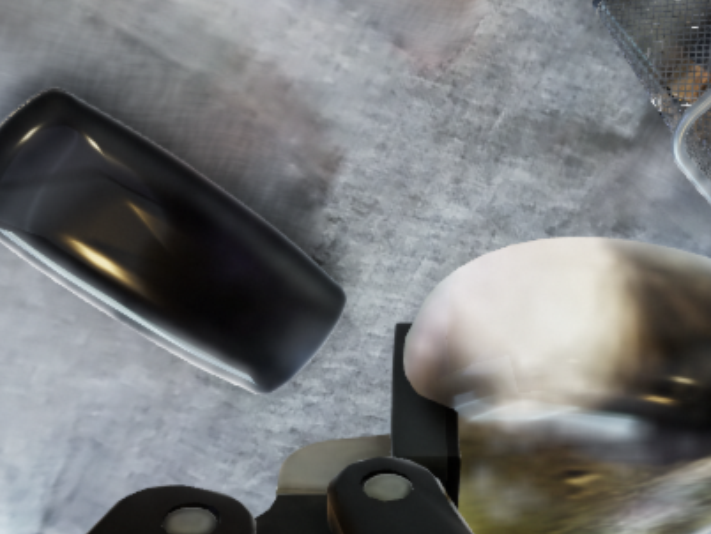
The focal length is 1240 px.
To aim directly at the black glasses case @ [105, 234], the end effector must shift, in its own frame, down.
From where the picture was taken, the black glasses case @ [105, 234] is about 44.1cm away.
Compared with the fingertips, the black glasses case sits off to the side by 13.4cm to the left.
